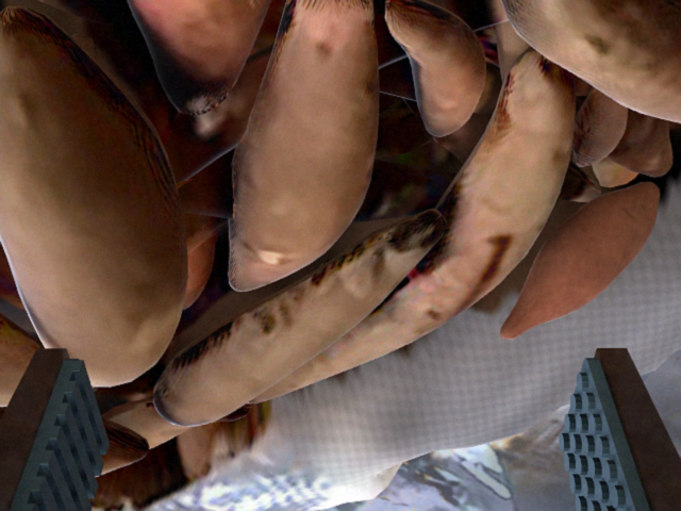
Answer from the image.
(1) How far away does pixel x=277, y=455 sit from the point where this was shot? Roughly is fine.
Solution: It's roughly 0.25m from the lens.
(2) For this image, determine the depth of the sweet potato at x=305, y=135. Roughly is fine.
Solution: About 0.17m.
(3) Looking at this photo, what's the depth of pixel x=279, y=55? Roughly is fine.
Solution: I'd estimate 0.16m.
